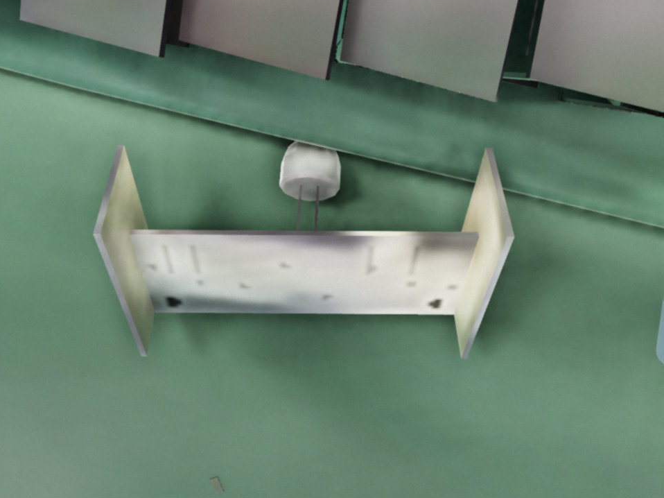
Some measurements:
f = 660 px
Query: How far does the arm still need to advance before the fingertips are even with the white panel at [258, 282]? I need it in cm. No need to be exact. Spell it out.
Result: five centimetres
Query: How far does the arm still need to advance before the fingertips are even with the point at [65, 302]? I need it in cm. No need to be exact. Spell it out.
Result: seven centimetres
Query: How far does the arm still need to advance before the fingertips are even with the point at [150, 368]? I need it in cm. No need to be exact. Spell it out.
Result: seven centimetres
Query: Give the two-axis move, ignoring depth, that centers the gripper on the point at [65, 302]. I need it in cm. No need to be exact. Spell it out.
Result: left by six centimetres, then down by four centimetres
Query: how far is the point at [150, 368] off the gripper line vertically in the hand cam
I need it in cm. No need to be exact. Spell it out.
Result: down by five centimetres
Query: Can you see if the white panel is left of the fingertips?
Result: yes
